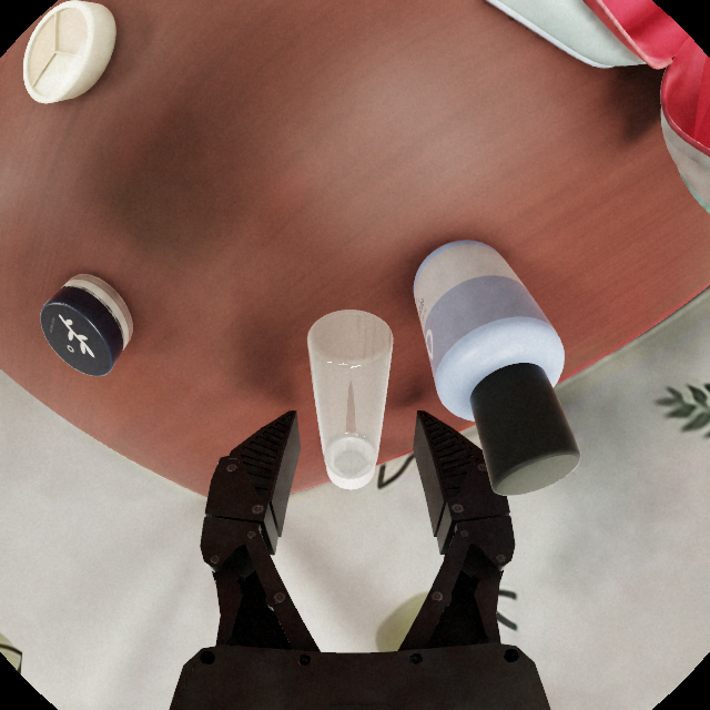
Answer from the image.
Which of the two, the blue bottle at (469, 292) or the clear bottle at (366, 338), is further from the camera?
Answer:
clear bottle
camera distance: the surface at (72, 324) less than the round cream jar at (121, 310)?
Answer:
yep
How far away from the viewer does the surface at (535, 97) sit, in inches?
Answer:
3.0
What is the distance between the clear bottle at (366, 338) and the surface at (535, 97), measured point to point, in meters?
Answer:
0.122
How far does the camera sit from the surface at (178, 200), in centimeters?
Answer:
10.8
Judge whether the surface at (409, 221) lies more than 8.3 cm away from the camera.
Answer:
yep
